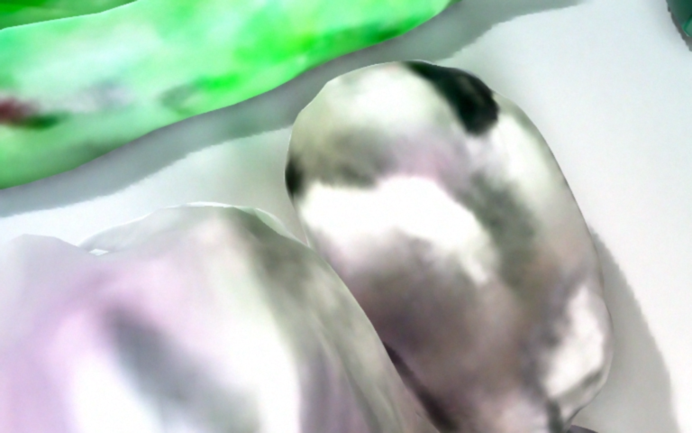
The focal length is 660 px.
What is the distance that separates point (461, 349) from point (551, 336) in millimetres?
19

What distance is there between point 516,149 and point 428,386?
0.195 ft

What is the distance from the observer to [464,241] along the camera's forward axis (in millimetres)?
142

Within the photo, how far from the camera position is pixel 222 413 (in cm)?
6.4

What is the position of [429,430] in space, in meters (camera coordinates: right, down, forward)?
(0.014, 0.036, 0.112)

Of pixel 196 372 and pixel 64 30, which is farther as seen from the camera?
pixel 64 30

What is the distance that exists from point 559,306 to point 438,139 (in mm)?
45

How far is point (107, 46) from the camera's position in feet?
0.554

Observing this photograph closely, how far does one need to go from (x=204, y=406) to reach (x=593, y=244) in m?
0.111

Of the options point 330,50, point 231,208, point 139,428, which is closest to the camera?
point 139,428

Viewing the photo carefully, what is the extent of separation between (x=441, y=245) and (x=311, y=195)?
32 millimetres

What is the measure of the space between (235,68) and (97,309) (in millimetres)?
114

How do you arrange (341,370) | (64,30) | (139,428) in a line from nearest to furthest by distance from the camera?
(139,428)
(341,370)
(64,30)

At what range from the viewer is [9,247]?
3.88 inches

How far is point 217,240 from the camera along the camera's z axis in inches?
3.81

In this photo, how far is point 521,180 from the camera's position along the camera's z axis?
151mm

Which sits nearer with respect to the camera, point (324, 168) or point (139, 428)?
point (139, 428)

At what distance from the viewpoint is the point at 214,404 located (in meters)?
0.065

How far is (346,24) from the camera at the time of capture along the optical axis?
0.190 meters

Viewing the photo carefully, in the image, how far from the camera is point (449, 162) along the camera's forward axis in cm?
14.7

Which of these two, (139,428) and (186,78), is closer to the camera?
(139,428)

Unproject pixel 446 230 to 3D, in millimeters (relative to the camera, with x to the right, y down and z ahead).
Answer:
(22, 3, 143)

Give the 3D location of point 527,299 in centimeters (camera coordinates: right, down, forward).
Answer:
(3.8, 1.7, 13.7)
